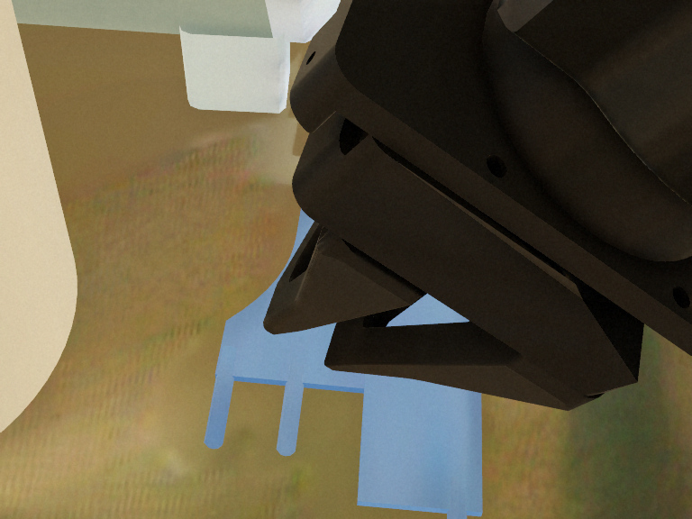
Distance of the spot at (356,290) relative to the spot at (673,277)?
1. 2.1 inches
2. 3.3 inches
1
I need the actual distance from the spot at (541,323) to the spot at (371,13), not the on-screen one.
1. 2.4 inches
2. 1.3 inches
1
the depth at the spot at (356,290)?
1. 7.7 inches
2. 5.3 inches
1
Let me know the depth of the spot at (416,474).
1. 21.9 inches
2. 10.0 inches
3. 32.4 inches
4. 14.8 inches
2
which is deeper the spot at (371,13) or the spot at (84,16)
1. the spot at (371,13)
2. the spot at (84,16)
2
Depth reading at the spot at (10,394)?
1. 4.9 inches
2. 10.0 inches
2
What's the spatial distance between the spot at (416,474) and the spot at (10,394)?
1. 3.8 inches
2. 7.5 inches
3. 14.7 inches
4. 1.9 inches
1
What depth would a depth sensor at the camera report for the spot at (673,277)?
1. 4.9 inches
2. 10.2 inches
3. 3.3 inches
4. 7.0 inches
4
